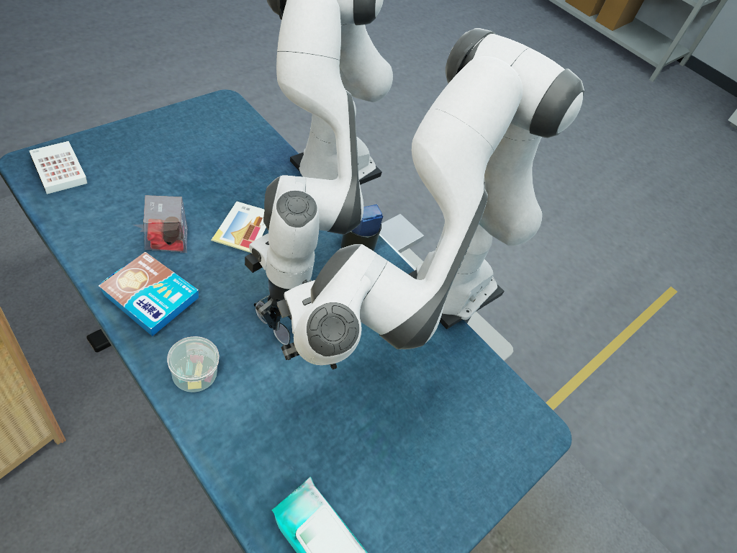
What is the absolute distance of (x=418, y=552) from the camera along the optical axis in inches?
42.42

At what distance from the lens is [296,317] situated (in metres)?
0.90

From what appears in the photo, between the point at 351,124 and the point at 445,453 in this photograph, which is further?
the point at 445,453

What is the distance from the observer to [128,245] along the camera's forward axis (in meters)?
1.39

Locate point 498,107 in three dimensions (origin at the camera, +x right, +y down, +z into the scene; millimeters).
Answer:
(175, -227, 795)

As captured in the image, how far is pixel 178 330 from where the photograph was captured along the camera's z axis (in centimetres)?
127.3

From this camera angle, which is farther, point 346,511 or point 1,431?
point 1,431

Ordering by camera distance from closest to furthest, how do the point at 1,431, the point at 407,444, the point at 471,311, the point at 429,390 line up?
1. the point at 407,444
2. the point at 429,390
3. the point at 471,311
4. the point at 1,431

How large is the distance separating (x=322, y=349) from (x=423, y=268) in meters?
0.70

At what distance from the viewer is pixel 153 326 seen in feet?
4.00

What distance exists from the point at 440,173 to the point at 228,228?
0.80 metres

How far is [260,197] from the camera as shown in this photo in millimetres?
1569

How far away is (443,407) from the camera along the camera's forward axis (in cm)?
127.6

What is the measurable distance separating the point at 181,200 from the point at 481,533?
96.3 centimetres

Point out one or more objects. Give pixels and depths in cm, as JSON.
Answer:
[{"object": "clear plastic jar", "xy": [177, 381], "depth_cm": 117.2}]

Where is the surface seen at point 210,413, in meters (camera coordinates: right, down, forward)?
(-0.313, 0.272, 1.169)

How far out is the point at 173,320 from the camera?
4.214 feet

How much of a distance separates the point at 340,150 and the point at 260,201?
54.4 centimetres
